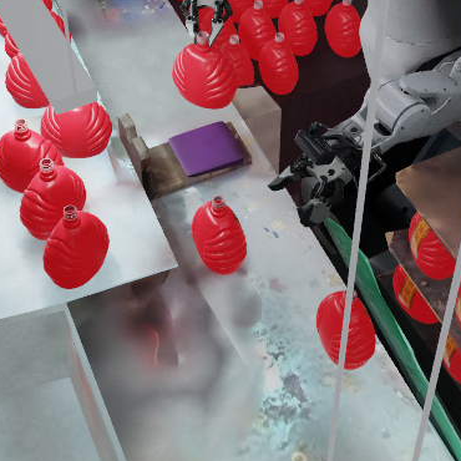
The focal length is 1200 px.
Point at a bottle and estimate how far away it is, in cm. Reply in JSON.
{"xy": [277, 61], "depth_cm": 301.5}
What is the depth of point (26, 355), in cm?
206.0
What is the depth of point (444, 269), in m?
2.19
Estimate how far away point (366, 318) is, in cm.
205.3
